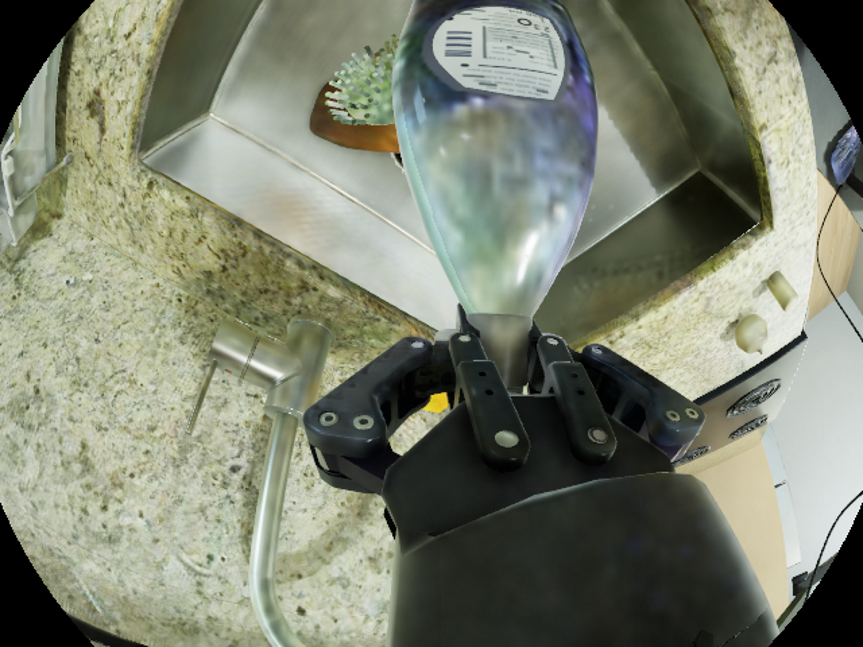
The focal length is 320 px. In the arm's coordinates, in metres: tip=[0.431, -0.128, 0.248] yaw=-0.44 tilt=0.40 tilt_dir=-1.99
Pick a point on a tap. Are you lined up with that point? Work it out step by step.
Tap: at (267, 370)
Where the gripper would land: (464, 150)
Offset right in the image: about -0.179 m
Offset up in the image: about -0.106 m
Image right, in the arm's axes = (cos(yaw), sin(yaw)) = (cos(-0.44), sin(-0.44)) = (0.905, -0.426)
Image up, in the arm's axes = (-sin(yaw), cos(yaw)) = (0.426, 0.905)
Move = offset right * image right + offset up * image up = -0.179 * (0.905, -0.426) + (-0.106) * (0.426, 0.905) = (-0.207, -0.020) m
New position = tip + move = (0.431, -0.128) + (-0.207, -0.020) = (0.224, -0.148) m
Distance to move = sqrt((-0.207)^2 + (-0.020)^2) = 0.208 m
Lined up (within 0.02 m)? 0.208 >= 0.02, so no
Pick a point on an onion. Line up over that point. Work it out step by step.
Onion: at (747, 340)
Where the gripper would land: (464, 150)
Offset right in the image: about 0.389 m
Offset up in the image: about -0.086 m
Image right, in the arm's axes = (cos(yaw), sin(yaw)) = (cos(-0.44), sin(-0.44)) = (0.905, -0.426)
Image up, in the arm's axes = (-sin(yaw), cos(yaw)) = (0.426, 0.905)
Move = offset right * image right + offset up * image up = 0.389 * (0.905, -0.426) + (-0.086) * (0.426, 0.905) = (0.315, -0.244) m
New position = tip + move = (0.431, -0.128) + (0.315, -0.244) = (0.746, -0.372) m
Distance to move = sqrt(0.315^2 + (-0.244)^2) = 0.398 m
Lined up before moving (within 0.02 m)? 0.398 >= 0.02, so no
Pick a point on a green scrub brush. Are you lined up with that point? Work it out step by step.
Green scrub brush: at (363, 103)
Where the gripper would land: (464, 150)
Offset right in the image: about -0.083 m
Offset up in the image: about 0.088 m
Image right, in the arm's axes = (cos(yaw), sin(yaw)) = (cos(-0.44), sin(-0.44)) = (0.905, -0.426)
Image up, in the arm's axes = (-sin(yaw), cos(yaw)) = (0.426, 0.905)
Move = offset right * image right + offset up * image up = -0.083 * (0.905, -0.426) + 0.088 * (0.426, 0.905) = (-0.038, 0.115) m
New position = tip + move = (0.431, -0.128) + (-0.038, 0.115) = (0.393, -0.013) m
Distance to move = sqrt((-0.038)^2 + 0.115^2) = 0.121 m
Lined up (within 0.02 m)? 0.121 >= 0.02, so no
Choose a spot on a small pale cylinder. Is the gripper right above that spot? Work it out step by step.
Small pale cylinder: at (789, 299)
Where the gripper would land: (464, 150)
Offset right in the image: about 0.386 m
Offset up in the image: about 0.003 m
Image right, in the arm's axes = (cos(yaw), sin(yaw)) = (cos(-0.44), sin(-0.44)) = (0.905, -0.426)
Image up, in the arm's axes = (-sin(yaw), cos(yaw)) = (0.426, 0.905)
Move = offset right * image right + offset up * image up = 0.386 * (0.905, -0.426) + 0.003 * (0.426, 0.905) = (0.351, -0.162) m
New position = tip + move = (0.431, -0.128) + (0.351, -0.162) = (0.782, -0.290) m
Distance to move = sqrt(0.351^2 + (-0.162)^2) = 0.387 m
Lined up (within 0.02 m)? 0.387 >= 0.02, so no
